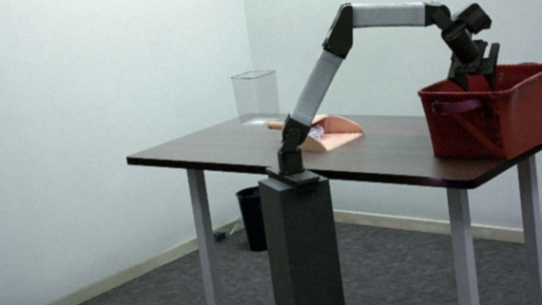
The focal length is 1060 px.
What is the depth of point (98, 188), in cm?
423.5
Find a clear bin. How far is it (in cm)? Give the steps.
Location: (248, 96)
Edge pixels: (235, 100), (277, 96)
Apparent size = √((277 − 235)² + (100 − 96)²) = 42 px
Physical size ≈ 13.9 cm
Depth = focal length × physical size ÷ apparent size = 1060 × 13.9 ÷ 42 = 350.8 cm
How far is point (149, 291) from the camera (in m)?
4.190
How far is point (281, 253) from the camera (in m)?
2.720
